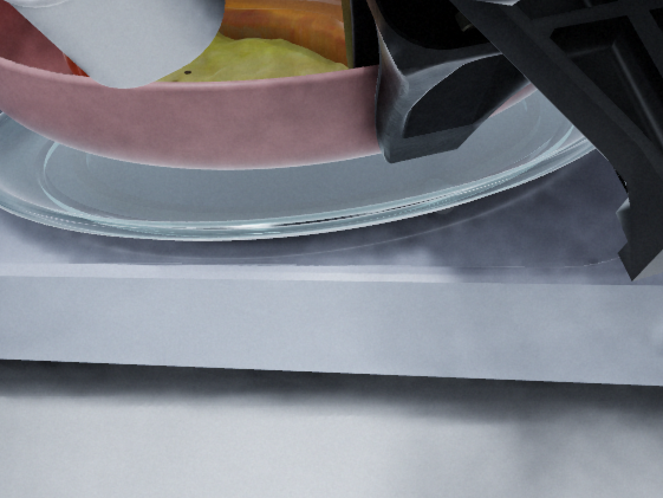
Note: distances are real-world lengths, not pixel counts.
Euclidean the spot at x=72, y=246–the spot at x=443, y=143	12.1 cm
the spot at x=298, y=69 depth (from camera)	25.3 cm
the spot at x=254, y=264 z distance from camera	24.8 cm
Euclidean distance the spot at x=509, y=2 to the spot at x=552, y=75	3.5 cm
nearer the camera, the spot at x=552, y=75 or the spot at x=467, y=408	The spot at x=552, y=75
